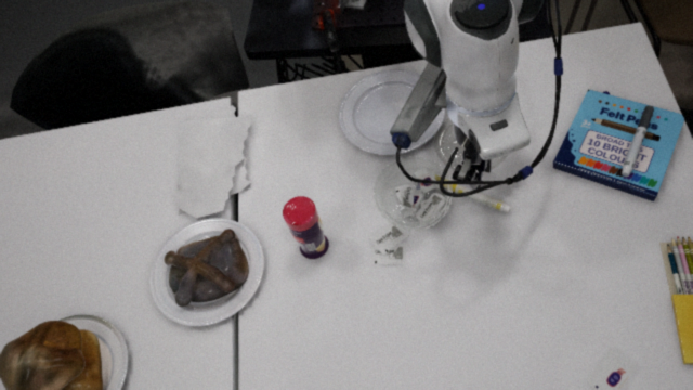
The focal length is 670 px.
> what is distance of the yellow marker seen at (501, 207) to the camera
1052 mm.
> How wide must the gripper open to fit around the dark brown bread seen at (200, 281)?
127 mm.
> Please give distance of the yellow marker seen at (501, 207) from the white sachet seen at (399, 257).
180 mm.
